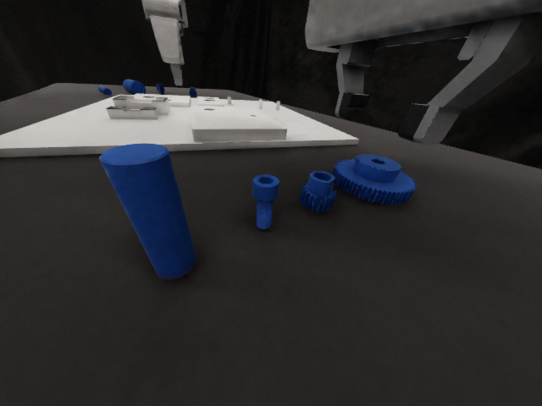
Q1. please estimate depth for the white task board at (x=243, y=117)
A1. 24.7 centimeters.

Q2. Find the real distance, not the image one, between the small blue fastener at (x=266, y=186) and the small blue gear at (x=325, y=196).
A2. 4.8 centimeters.

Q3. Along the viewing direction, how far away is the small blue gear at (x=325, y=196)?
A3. 11.3 centimeters.

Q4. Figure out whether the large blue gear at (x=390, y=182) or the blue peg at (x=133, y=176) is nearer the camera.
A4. The blue peg.

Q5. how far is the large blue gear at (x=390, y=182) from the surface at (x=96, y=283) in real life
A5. 18.0 centimeters.

